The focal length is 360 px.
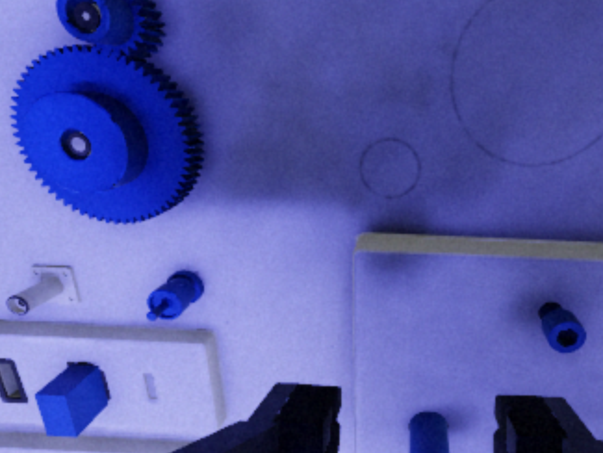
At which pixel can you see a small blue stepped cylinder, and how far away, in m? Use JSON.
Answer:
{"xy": [167, 309], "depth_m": 0.166}

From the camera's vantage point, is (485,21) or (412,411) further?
(412,411)

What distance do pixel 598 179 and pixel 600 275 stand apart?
0.117 ft

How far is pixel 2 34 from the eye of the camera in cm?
15.9

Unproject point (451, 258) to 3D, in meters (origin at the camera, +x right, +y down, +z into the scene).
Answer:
(0.057, 0.012, 0.122)

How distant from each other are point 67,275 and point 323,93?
0.135 metres

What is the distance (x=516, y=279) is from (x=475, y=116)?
0.202ft

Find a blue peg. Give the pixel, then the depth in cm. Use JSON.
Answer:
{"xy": [431, 440], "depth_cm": 13.7}

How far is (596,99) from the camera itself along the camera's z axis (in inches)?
3.85

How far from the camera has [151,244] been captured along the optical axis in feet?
0.573

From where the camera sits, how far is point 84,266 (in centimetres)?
18.9

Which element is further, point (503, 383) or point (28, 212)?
point (28, 212)

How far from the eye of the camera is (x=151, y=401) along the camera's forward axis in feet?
0.641

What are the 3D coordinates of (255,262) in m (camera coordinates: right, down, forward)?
(-0.013, 0.014, 0.163)

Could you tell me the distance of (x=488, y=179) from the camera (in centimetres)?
12.0

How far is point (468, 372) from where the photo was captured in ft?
0.447

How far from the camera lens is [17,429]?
240mm

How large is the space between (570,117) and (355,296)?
0.102m
